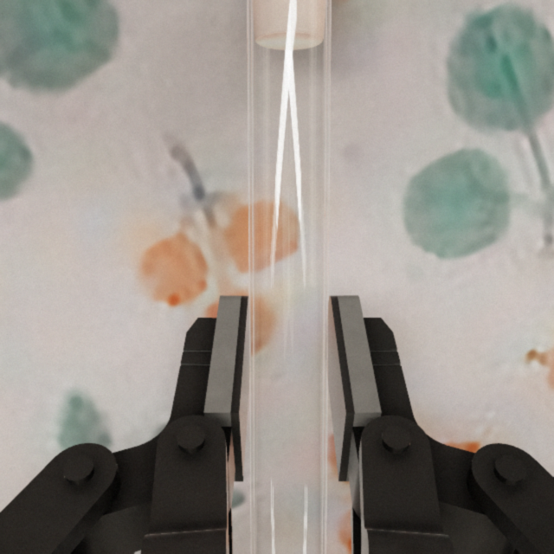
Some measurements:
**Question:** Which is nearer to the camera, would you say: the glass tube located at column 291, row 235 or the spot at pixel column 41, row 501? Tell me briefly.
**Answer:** the spot at pixel column 41, row 501

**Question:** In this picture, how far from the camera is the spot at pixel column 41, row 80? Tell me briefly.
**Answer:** Maybe 164 mm.

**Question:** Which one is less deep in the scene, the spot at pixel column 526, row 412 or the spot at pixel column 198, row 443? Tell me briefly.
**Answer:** The spot at pixel column 198, row 443 is closer.

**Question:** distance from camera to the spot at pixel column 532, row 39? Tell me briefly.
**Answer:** Depth: 166 mm.

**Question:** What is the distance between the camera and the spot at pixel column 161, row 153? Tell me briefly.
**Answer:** The depth is 168 mm.

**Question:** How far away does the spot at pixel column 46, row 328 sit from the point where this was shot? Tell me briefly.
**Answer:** Depth: 174 mm.

